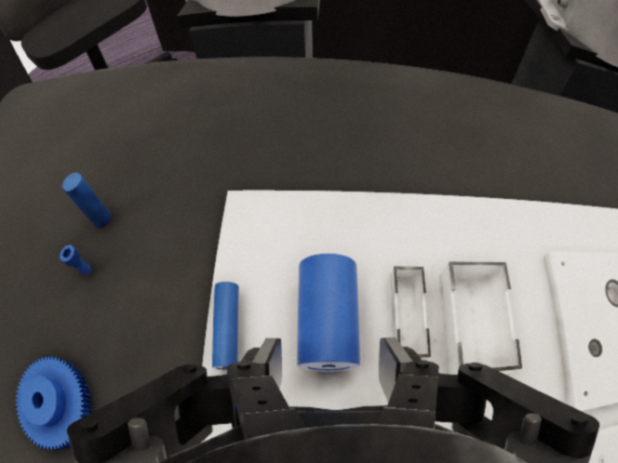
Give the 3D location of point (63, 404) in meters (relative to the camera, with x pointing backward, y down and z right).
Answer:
(-0.182, 0.106, -0.155)

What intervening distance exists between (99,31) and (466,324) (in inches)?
51.34

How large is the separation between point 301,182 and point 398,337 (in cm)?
13.3

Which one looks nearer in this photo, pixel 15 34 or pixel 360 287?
pixel 360 287

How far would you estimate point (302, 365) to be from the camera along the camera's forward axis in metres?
0.182

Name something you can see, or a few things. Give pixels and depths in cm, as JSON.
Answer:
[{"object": "large blue gear", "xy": [55, 387], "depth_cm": 18.2}, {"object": "thin blue rod", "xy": [221, 331], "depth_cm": 19.7}, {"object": "blue peg", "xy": [81, 191], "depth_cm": 22.3}, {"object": "thick blue cylinder", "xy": [321, 290], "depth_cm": 18.9}]

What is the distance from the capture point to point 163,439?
0.092 meters

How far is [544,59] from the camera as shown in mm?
456

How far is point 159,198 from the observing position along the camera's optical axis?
10.62 inches

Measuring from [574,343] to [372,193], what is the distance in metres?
0.171

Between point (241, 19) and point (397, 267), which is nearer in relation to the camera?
point (397, 267)

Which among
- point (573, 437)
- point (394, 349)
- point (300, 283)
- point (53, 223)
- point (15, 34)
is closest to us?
point (573, 437)

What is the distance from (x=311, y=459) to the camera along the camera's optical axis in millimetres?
33

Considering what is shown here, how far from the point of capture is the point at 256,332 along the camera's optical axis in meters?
0.212

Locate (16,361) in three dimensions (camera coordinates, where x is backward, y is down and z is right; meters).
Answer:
(-0.206, 0.092, -0.217)

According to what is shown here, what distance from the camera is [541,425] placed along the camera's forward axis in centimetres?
7.5

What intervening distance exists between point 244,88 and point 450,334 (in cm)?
27.1

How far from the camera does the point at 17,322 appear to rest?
8.70 inches
